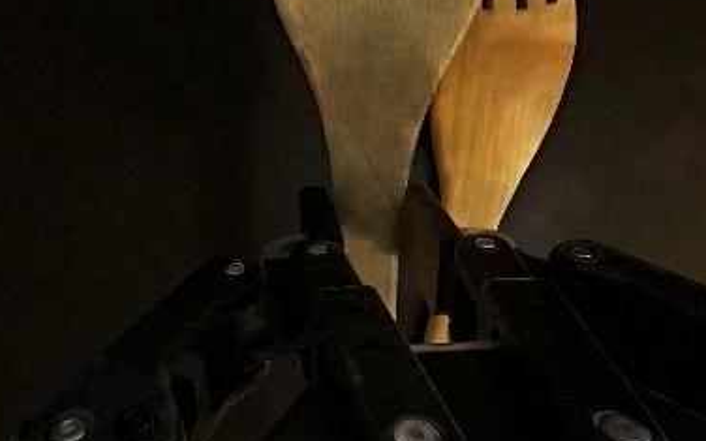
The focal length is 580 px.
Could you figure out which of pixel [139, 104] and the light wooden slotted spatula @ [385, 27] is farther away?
pixel [139, 104]
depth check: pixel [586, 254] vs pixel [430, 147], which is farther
pixel [430, 147]
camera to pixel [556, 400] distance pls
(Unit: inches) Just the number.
3.2
